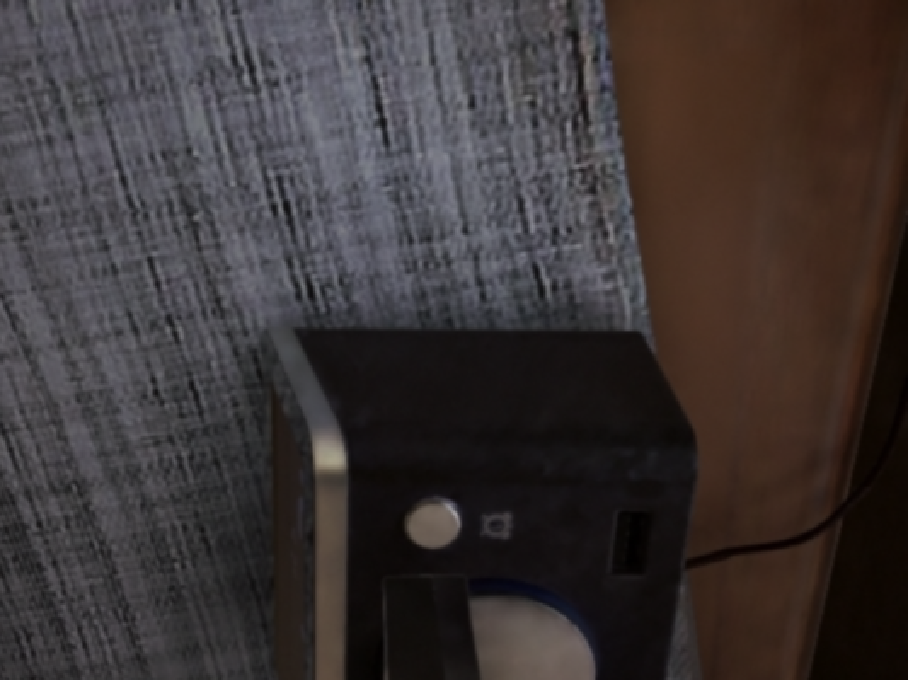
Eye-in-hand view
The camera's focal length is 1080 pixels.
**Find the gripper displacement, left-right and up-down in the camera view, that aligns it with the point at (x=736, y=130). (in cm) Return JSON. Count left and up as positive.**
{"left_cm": -7.2, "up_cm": 5.8}

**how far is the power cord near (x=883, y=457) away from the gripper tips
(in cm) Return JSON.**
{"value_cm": 14.7}

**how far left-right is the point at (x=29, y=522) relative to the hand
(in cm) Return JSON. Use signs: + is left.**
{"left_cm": 9.3}

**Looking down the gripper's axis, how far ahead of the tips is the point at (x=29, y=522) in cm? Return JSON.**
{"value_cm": 9.7}

